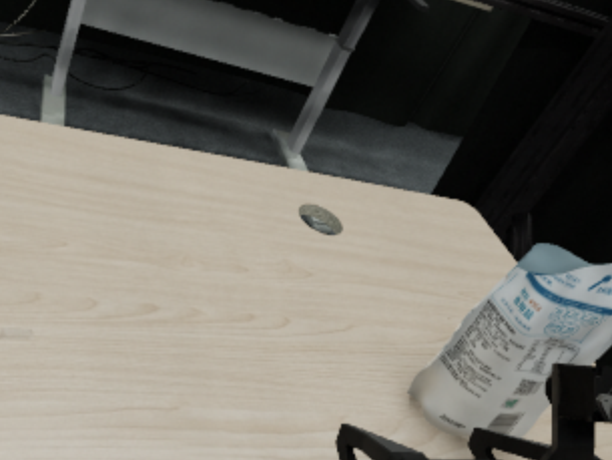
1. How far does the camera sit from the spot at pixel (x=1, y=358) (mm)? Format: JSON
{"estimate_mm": 449}
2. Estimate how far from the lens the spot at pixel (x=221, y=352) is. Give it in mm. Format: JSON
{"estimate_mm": 547}
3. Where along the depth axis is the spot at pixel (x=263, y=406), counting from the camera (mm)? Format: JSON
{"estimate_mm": 524}
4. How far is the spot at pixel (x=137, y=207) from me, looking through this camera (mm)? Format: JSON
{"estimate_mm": 639}
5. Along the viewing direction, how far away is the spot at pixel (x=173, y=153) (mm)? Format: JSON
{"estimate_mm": 738}
